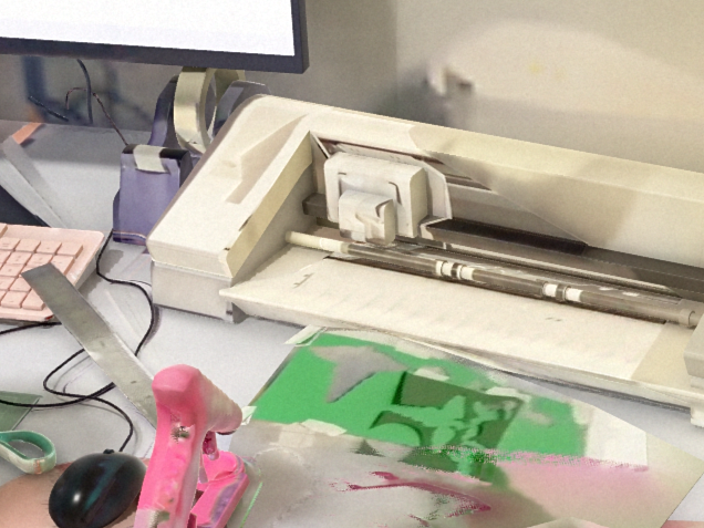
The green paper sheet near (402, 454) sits 2.35 m from the camera.
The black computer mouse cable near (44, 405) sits 2.48 m from the camera.
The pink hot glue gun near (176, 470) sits 2.20 m from the camera.
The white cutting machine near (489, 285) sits 2.55 m from the camera.
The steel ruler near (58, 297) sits 2.61 m from the camera.
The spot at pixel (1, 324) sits 2.62 m from the camera.
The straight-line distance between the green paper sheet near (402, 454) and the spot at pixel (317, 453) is 0.06 m.
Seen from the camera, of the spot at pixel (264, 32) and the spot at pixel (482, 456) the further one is the spot at pixel (264, 32).
